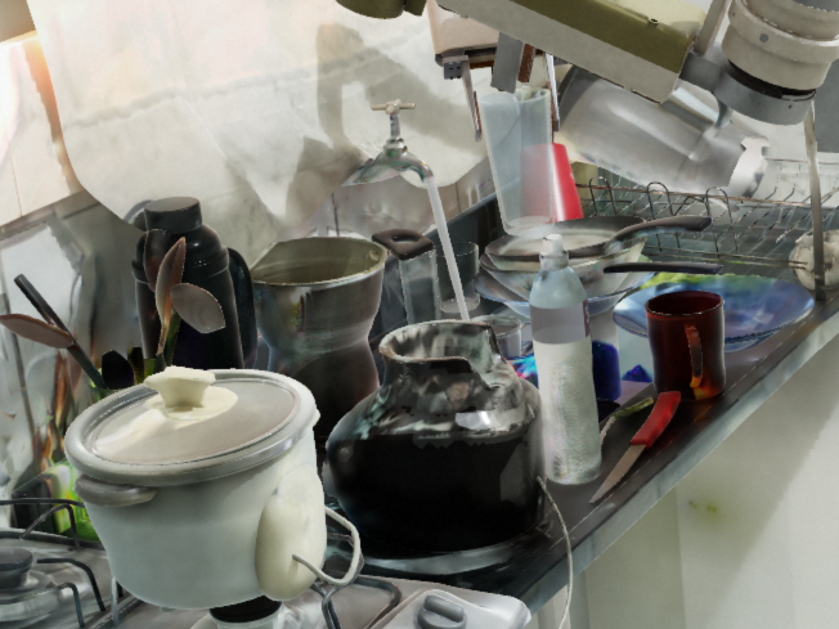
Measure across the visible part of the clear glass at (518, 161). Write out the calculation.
Real size ≈ 6.6 cm
Edge pixels: (490, 163), (553, 160)
Apparent size = √((553 - 490)² + (163 - 160)²) = 63 px
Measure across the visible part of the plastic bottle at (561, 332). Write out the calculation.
Real size ≈ 26.6 cm
Edge pixels: (552, 234), (575, 484)
Apparent size = √((575 - 552)² + (484 - 234)²) = 251 px
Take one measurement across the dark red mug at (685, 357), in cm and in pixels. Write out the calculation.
Real size ≈ 13.3 cm
Edge pixels: (684, 290), (686, 401)
Apparent size = √((686 - 684)² + (401 - 290)²) = 111 px
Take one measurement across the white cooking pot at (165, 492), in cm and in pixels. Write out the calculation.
Real size ≈ 19.1 cm
Edge pixels: (83, 501), (319, 478)
Apparent size = √((319 - 83)² + (501 - 478)²) = 237 px
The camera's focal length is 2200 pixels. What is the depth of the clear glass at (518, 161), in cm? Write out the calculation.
Distance = focal length × real size / apparent size = 2200 × 6.6 / 63 = 230.5 cm
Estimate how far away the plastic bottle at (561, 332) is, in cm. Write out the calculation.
Distance = focal length × real size / apparent size = 2200 × 26.6 / 251 = 233.1 cm
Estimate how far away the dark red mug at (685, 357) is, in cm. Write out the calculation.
Distance = focal length × real size / apparent size = 2200 × 13.3 / 111 = 263.6 cm
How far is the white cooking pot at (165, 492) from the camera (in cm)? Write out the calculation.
Distance = focal length × real size / apparent size = 2200 × 19.1 / 237 = 177.3 cm
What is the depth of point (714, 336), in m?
2.453
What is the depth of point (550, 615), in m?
2.691
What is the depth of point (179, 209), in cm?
224.5
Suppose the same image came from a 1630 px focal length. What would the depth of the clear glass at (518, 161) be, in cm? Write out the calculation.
Distance = focal length × real size / apparent size = 1630 × 6.6 / 63 = 170.8 cm
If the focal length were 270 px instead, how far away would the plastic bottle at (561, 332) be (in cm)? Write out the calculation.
Distance = focal length × real size / apparent size = 270 × 26.6 / 251 = 28.6 cm
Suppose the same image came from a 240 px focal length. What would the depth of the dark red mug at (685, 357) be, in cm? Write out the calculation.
Distance = focal length × real size / apparent size = 240 × 13.3 / 111 = 28.8 cm
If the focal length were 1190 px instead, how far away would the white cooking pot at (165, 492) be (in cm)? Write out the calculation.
Distance = focal length × real size / apparent size = 1190 × 19.1 / 237 = 95.9 cm
